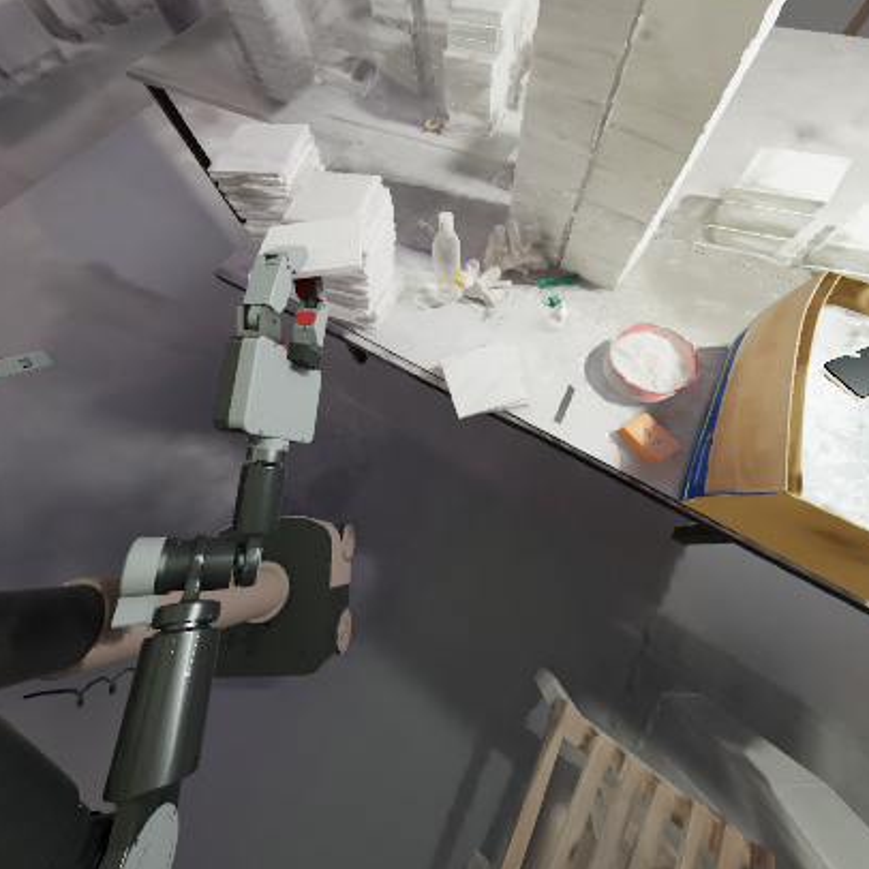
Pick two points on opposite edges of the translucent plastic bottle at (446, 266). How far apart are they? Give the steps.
Actual size ≈ 14.9 cm
Endpoints: (445, 237), (448, 301)
Size in pixels = √((448 − 445)² + (301 − 237)²) = 64 px
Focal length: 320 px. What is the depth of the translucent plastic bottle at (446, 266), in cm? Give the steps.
Distance from the camera = focal length × actual size ÷ size in pixels = 320 × 14.9 ÷ 64 = 74.5 cm
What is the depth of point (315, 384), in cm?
48.0
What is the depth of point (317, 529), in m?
1.18
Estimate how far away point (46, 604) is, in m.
0.51
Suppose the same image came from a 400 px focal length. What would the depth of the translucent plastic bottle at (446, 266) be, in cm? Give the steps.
Distance from the camera = focal length × actual size ÷ size in pixels = 400 × 14.9 ÷ 64 = 93.1 cm
